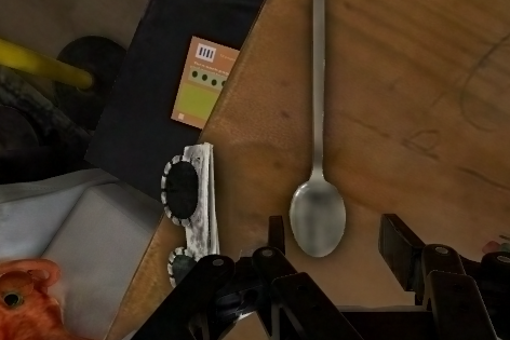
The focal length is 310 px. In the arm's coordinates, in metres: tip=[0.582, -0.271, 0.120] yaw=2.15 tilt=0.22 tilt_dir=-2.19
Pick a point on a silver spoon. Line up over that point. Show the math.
Silver spoon: pixel (317, 195)
Where the gripper would land: (324, 214)
Gap right in the picture ≈ -0.004 m
Gap up in the picture ≈ 0.012 m
Picture right, in the arm's axes = (cos(yaw), sin(yaw)) = (cos(2.15), sin(2.15)) = (-0.547, 0.837)
Picture up, in the arm's axes = (-sin(yaw), cos(yaw)) = (-0.837, -0.547)
Move = gap right × picture right + gap up × picture up = -0.004 × (-0.547, 0.837) + 0.012 × (-0.837, -0.547) = (-0.008, -0.010) m
Target = tip + move = (0.582, -0.271) + (-0.008, -0.010) = (0.574, -0.281) m
Distance to move = √((-0.008)² + (-0.010)²) = 0.013 m
Lined up to begin with (within 0.02 m)? 0.013 < 0.02, so yes
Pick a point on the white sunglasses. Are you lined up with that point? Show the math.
White sunglasses: pixel (192, 201)
Where the gripper would land: (324, 214)
Gap right in the picture ≈ -0.083 m
Gap up in the picture ≈ 0.012 m
Picture right, in the arm's axes = (cos(yaw), sin(yaw)) = (cos(2.15), sin(2.15)) = (-0.547, 0.837)
Picture up, in the arm's axes = (-sin(yaw), cos(yaw)) = (-0.837, -0.547)
Move = gap right × picture right + gap up × picture up = -0.083 × (-0.547, 0.837) + 0.012 × (-0.837, -0.547) = (0.035, -0.076) m
Target = tip + move = (0.582, -0.271) + (0.035, -0.076) = (0.617, -0.347) m
Distance to move = √(0.035² + (-0.076)²) = 0.084 m
Lined up (within 0.02 m)? 0.084 ≥ 0.02, so no
